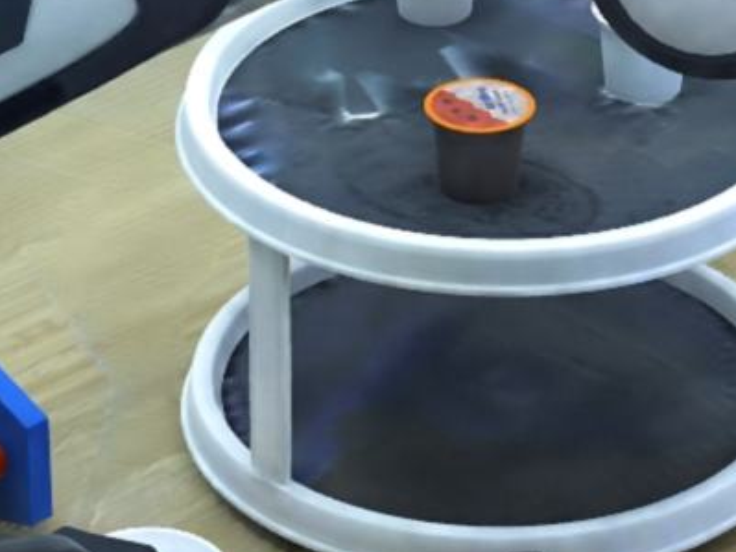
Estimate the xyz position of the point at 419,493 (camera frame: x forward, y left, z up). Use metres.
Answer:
(2.236, -0.025, -0.104)

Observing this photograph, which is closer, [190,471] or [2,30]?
[2,30]

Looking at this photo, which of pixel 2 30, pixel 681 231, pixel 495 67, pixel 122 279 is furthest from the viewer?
pixel 122 279

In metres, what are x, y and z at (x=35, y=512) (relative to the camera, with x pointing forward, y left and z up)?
(2.192, 0.155, -0.110)

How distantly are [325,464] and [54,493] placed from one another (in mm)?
133

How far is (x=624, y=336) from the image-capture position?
2.358 metres

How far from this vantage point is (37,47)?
1.692 meters

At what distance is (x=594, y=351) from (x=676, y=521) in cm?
16.3

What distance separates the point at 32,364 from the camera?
2.374 metres

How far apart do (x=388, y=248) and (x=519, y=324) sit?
26.7cm

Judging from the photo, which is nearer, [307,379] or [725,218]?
[725,218]

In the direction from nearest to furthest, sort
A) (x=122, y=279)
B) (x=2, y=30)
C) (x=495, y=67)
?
1. (x=2, y=30)
2. (x=495, y=67)
3. (x=122, y=279)

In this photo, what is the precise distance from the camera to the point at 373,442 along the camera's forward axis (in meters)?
2.275

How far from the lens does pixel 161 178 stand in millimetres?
2536

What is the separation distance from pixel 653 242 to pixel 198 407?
27.8 cm

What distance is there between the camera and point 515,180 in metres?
2.165

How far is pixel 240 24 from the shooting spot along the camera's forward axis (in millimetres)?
2287

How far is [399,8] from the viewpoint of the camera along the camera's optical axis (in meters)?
2.321

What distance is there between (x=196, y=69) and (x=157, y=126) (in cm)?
33.9

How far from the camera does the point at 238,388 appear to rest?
91.20 inches

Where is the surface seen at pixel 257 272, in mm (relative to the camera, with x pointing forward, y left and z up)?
(2174, 51, 2)

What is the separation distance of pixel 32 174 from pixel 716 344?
1.351 ft
